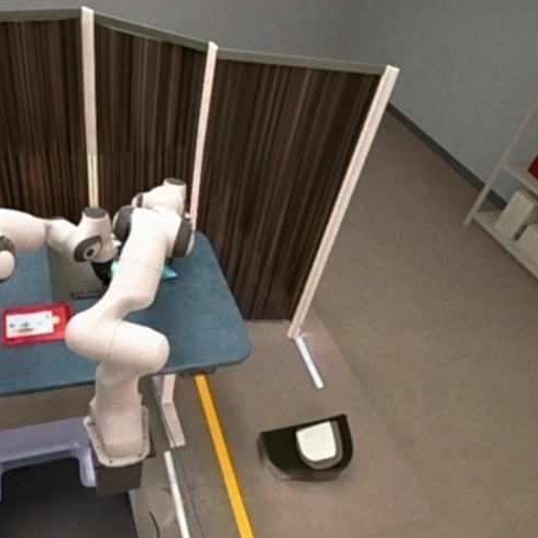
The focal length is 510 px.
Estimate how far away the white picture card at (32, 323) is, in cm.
159.7
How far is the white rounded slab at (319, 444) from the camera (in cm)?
214.7
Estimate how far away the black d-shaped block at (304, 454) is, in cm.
227.6
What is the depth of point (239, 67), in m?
1.777
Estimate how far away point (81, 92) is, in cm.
202.6
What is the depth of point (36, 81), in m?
1.877
